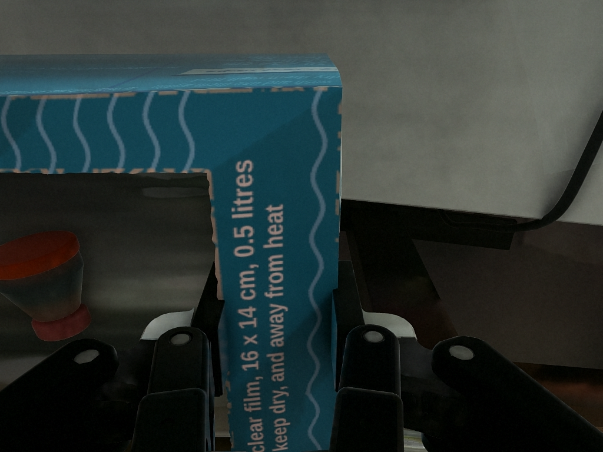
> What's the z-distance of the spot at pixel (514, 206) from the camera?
approx. 374 millimetres
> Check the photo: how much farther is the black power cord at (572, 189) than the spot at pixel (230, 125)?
approx. 234 millimetres
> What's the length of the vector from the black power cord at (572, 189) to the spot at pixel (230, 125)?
approx. 310 millimetres
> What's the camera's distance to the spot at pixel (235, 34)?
approx. 326 millimetres
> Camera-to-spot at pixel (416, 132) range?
approx. 352 millimetres
